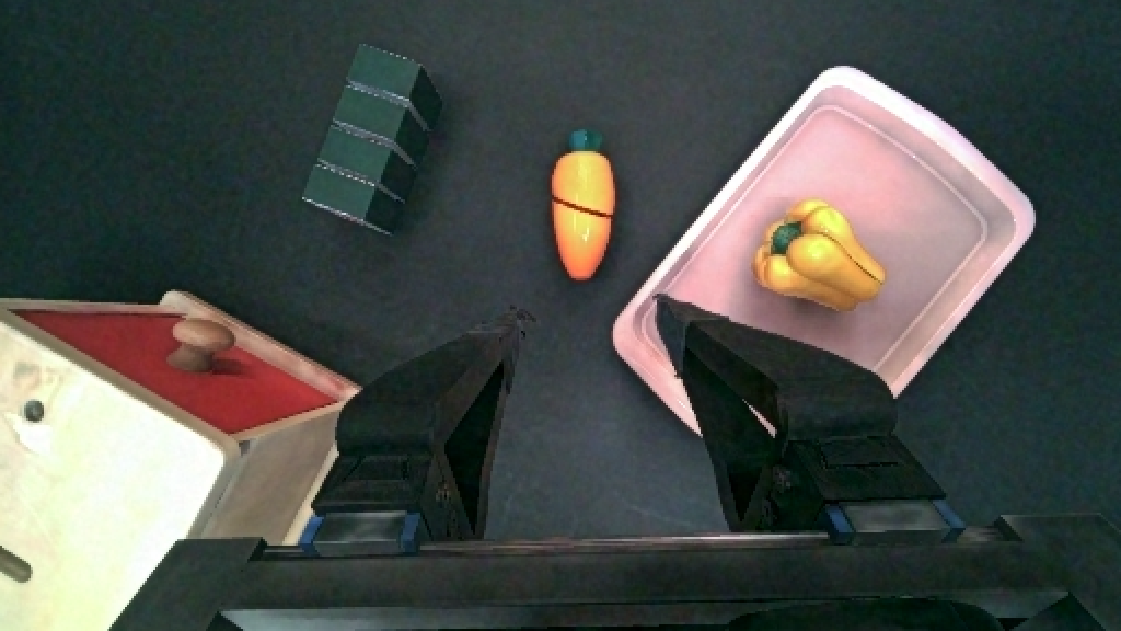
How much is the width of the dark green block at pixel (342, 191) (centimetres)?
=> 2.3 cm
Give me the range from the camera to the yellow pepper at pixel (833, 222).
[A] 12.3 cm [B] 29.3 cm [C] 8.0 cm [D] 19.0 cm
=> D
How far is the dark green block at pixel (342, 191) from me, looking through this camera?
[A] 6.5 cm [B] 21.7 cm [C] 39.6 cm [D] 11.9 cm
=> B
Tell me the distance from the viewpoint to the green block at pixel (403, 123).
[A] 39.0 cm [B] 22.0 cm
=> B
